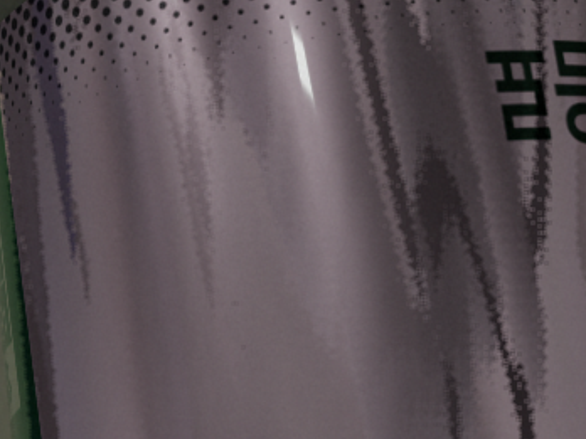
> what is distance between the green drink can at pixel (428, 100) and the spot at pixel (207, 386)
21 millimetres
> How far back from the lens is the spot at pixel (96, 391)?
125 millimetres
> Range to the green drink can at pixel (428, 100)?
121 millimetres
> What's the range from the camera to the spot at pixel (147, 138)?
124 millimetres
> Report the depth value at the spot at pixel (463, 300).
118 millimetres
